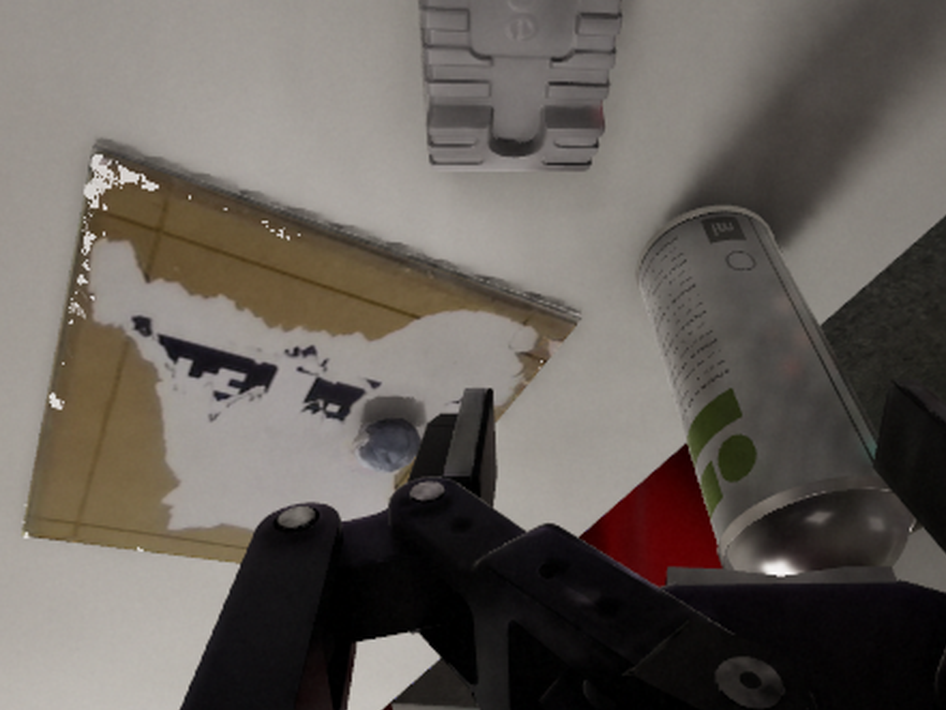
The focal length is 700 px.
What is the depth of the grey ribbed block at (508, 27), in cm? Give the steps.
Physical size: about 5.4 cm
Opposite edges: (420, 27), (622, 27)
Size in pixels = 622 - 420 = 202 px
Depth = focal length * physical size / size in pixels = 700 * 5.4 / 202 = 18.7 cm
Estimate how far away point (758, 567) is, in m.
0.22
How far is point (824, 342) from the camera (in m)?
0.26
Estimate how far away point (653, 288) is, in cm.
30.4
